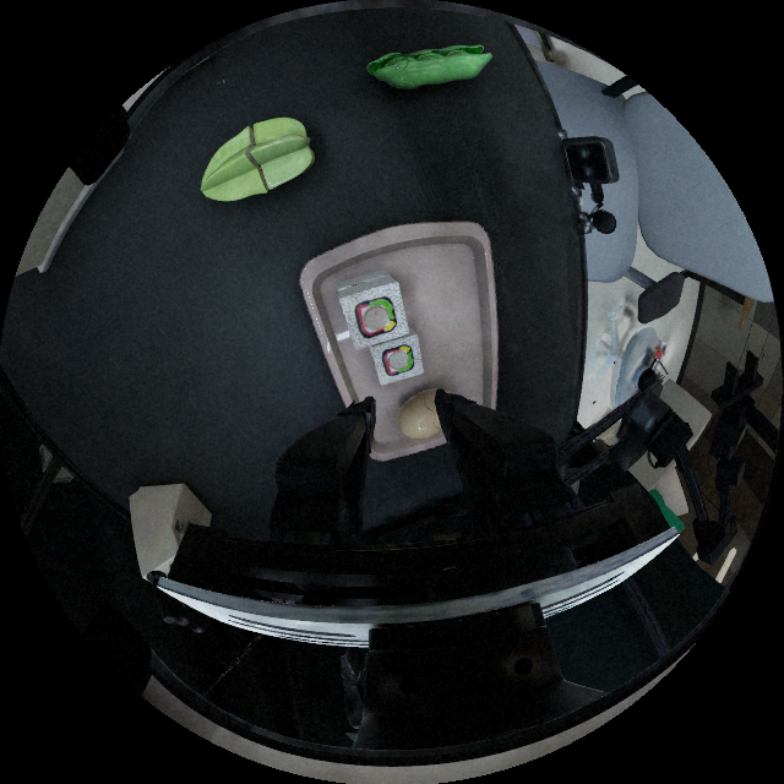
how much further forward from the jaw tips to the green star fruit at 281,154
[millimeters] ~40 millimeters.
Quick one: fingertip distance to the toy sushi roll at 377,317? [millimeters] ~54 millimeters.
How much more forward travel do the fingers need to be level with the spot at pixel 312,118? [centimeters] ~7.7 centimeters.
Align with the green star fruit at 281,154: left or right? Left.
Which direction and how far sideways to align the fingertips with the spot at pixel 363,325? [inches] 0.9 inches left.
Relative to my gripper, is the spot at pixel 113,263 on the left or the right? Left.
